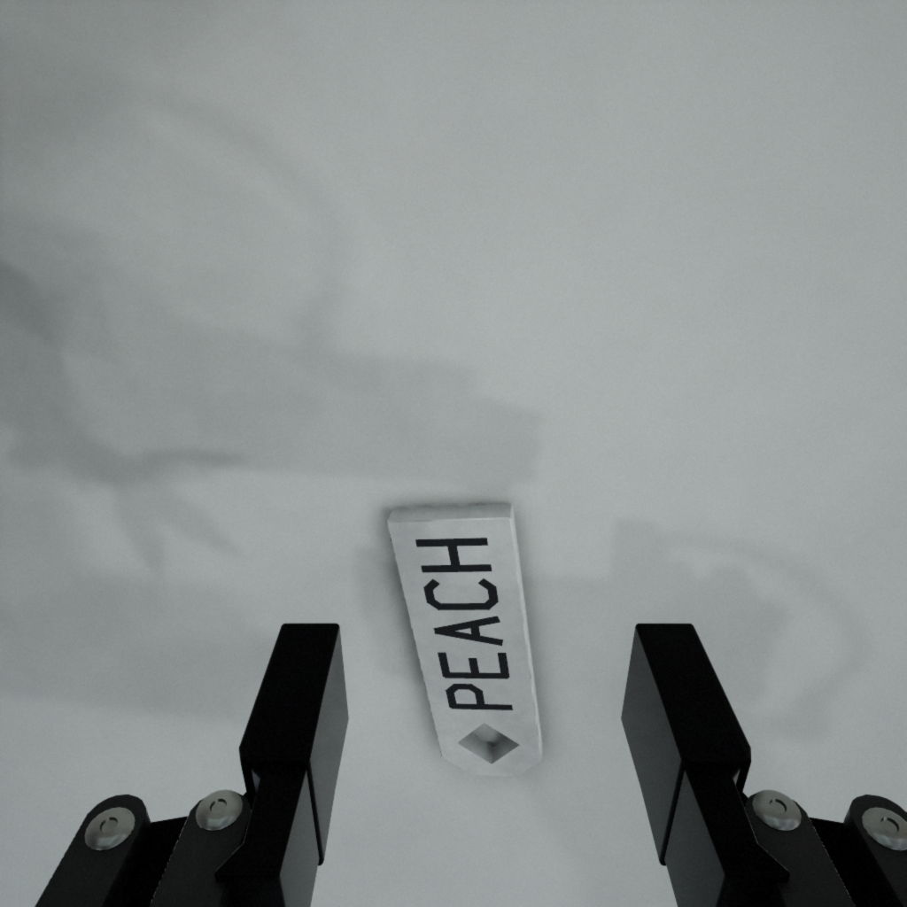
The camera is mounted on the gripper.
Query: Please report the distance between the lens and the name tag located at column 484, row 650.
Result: 166 millimeters
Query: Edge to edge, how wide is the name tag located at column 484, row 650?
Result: 27 millimeters
